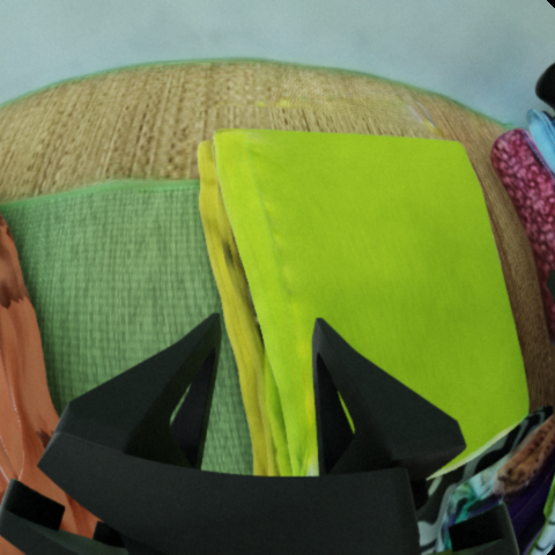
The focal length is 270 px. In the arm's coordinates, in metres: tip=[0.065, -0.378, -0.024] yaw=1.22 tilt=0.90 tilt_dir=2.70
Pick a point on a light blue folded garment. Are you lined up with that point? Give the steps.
Light blue folded garment: pixel (547, 155)
Spot straight below the gripper: (256, 339)
Gap right in the image ≈ 0.340 m
Gap up in the image ≈ 0.201 m
Image right, in the arm's axes = (cos(yaw), sin(yaw)) = (cos(1.22), sin(1.22)) = (0.344, 0.939)
Image up, in the arm's axes = (-sin(yaw), cos(yaw)) = (-0.939, 0.344)
Move = gap right × image right + gap up × image up = 0.340 × (0.344, 0.939) + 0.201 × (-0.939, 0.344) = (-0.072, 0.388) m
Target = tip + move = (0.065, -0.378) + (-0.072, 0.388) = (-0.007, 0.010) m
Length of the move = √((-0.072)² + 0.388²) = 0.395 m
Lined up (within 0.02 m)? 0.395 ≥ 0.02, so no
